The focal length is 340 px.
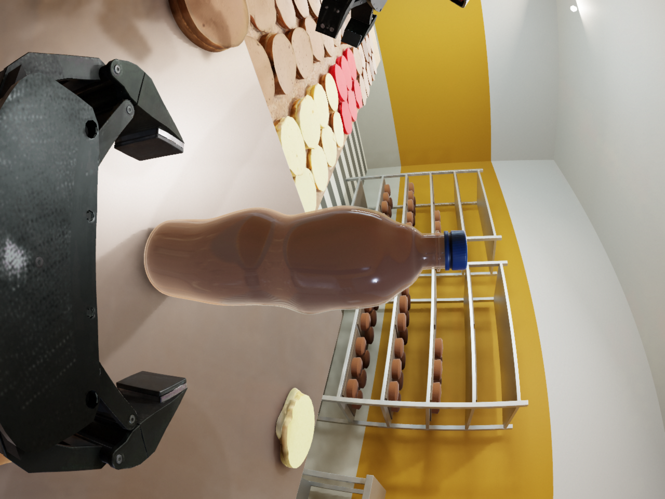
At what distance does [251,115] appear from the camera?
18.93 inches

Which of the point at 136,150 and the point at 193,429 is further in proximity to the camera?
the point at 193,429

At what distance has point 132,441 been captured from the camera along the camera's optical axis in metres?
0.089

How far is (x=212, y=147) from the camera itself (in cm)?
39.4

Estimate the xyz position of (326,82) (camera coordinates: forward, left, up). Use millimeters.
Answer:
(1054, 22, 567)

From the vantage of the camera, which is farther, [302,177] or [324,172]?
[324,172]

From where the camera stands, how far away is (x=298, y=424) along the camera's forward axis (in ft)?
1.810

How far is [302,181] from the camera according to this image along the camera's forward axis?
87.0 cm

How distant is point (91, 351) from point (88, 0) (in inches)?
12.70

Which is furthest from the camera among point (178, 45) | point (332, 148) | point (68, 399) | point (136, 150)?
point (332, 148)

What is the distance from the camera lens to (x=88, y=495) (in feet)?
0.588

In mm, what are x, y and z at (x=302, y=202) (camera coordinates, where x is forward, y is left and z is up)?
(869, 78, 122)

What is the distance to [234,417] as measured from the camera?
408 mm

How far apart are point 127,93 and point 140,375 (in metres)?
0.122

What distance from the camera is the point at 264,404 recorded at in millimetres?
485

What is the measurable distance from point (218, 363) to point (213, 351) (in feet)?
0.067

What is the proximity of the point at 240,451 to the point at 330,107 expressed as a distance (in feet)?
3.435
